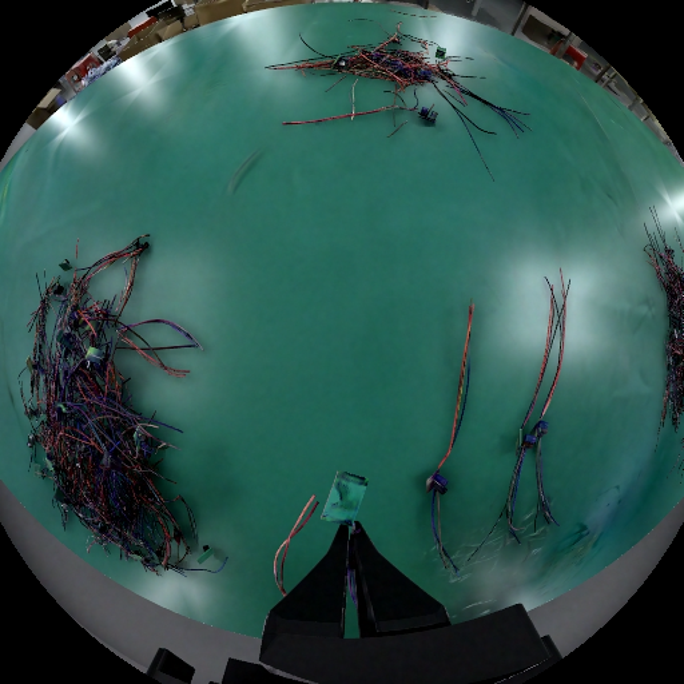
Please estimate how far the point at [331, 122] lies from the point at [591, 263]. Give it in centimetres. approximately 33.4 cm
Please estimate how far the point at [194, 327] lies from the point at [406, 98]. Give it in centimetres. approximately 34.7 cm
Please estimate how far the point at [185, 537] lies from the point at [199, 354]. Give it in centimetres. approximately 20.4 cm
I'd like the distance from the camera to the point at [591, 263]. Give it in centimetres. approximately 20.4 cm
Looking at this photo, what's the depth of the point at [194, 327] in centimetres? approximately 20.5 cm
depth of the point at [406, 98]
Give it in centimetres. approximately 21.7 cm
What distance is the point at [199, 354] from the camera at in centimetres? approximately 20.4 cm
